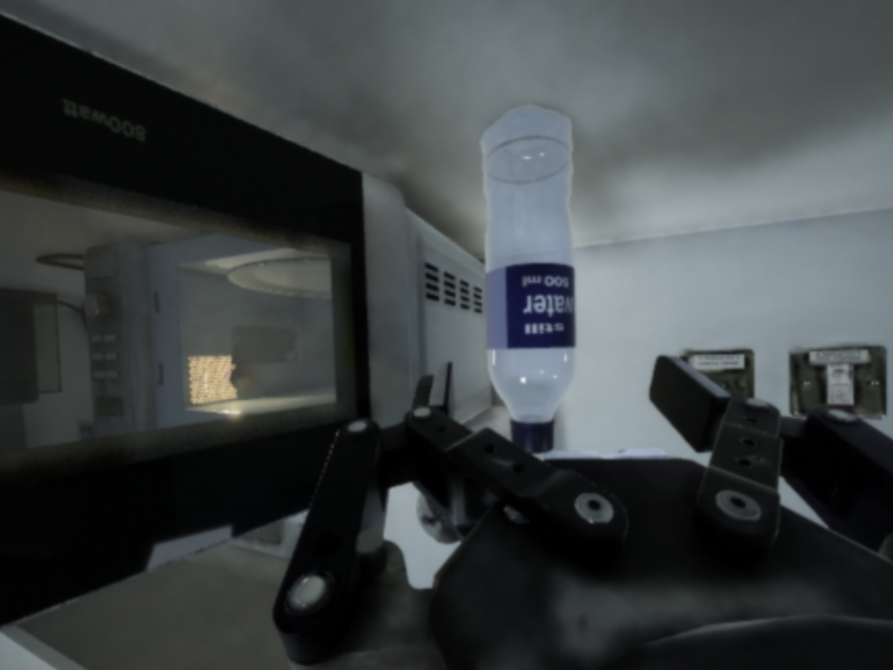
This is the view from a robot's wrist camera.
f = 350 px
Question: How long is it, the water bottle at (x=523, y=363)? I need it in m. No need to be exact. Leave out the unit.
Answer: 0.20

Question: What's the camera's distance to the water bottle at (x=523, y=363)? I need it in m. No need to be exact. Leave out the unit.
Answer: 0.22

Question: For the water bottle at (x=523, y=363), is its width over 0.1 m? Reply YES or NO.
Answer: NO

